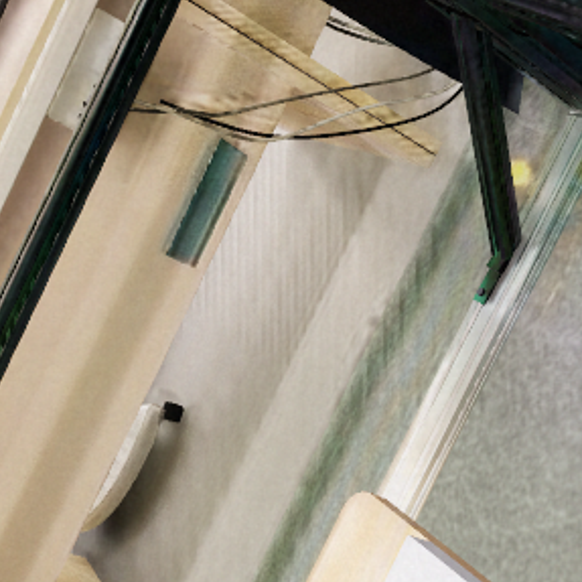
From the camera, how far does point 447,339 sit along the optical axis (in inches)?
63.93

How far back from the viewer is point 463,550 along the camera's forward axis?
1418mm

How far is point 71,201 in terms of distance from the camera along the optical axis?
1224 millimetres

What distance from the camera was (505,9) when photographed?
1323 mm

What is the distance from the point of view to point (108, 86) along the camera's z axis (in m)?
1.198

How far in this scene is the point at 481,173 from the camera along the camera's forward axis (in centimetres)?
148.6

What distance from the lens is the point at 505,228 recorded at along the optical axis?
1.501 meters
